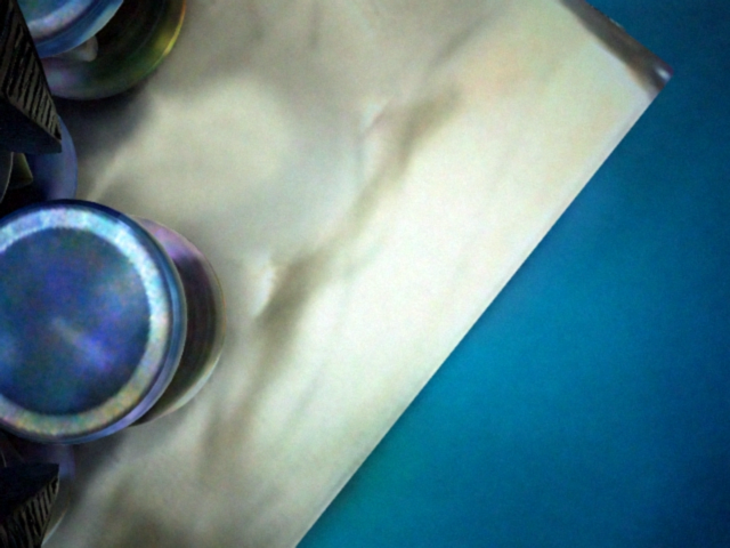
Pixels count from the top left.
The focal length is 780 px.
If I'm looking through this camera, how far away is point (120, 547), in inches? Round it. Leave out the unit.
9
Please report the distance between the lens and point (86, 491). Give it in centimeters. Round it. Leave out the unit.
23
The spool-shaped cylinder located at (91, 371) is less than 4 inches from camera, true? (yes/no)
no
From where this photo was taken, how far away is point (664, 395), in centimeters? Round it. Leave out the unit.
31
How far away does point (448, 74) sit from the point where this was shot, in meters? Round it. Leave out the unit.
0.23
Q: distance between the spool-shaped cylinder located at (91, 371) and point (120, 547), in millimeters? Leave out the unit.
72
